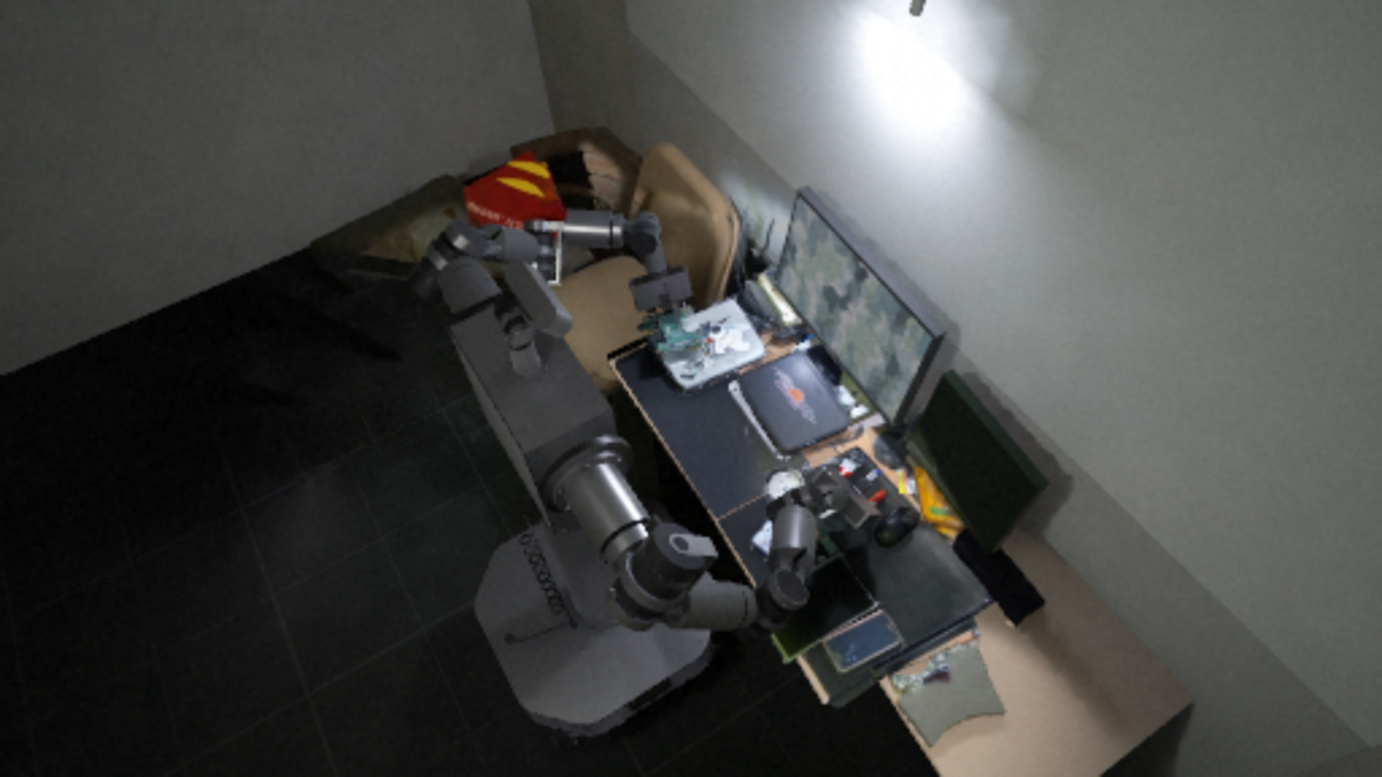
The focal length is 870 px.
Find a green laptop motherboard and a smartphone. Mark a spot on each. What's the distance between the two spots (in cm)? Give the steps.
Green laptop motherboard: pixel (695, 338), depth ≈ 224.7 cm
Smartphone: pixel (846, 648), depth ≈ 185.4 cm
Offset across the image ≈ 75.6 cm
Depth offset = 224.7 - 185.4 = 39.3 cm
Distance = √(offset across the image² + depth offset²) = √(75.6² + 39.3²) = 85.2 cm
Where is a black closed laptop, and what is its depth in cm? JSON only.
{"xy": [781, 392], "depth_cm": 220.7}
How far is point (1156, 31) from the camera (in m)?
1.179
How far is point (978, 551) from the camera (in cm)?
194.6
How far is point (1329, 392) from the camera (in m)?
1.205
